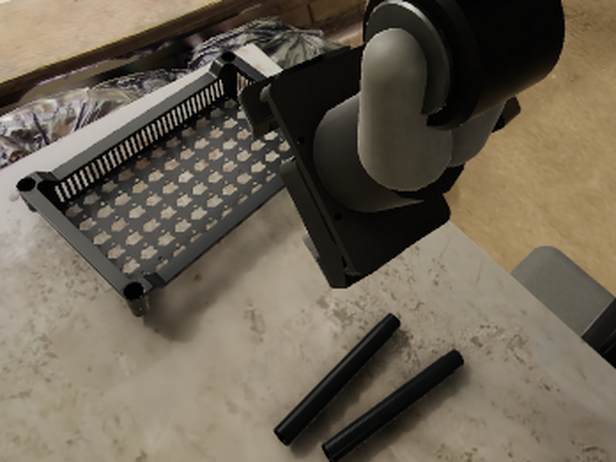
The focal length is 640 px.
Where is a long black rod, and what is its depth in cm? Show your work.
Location: (346, 370)
Opposite edges: (279, 439), (397, 318)
Size in the image = sqrt((397 - 279)**2 + (439 - 318)**2) = 169 px
Real size ~ 13.7 cm
Distance = focal length * real size / size in the image = 640 * 13.7 / 169 = 51.9 cm
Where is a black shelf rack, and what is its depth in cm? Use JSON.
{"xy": [227, 66], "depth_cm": 70.0}
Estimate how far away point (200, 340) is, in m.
0.548
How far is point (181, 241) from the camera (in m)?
0.603
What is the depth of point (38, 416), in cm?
49.6
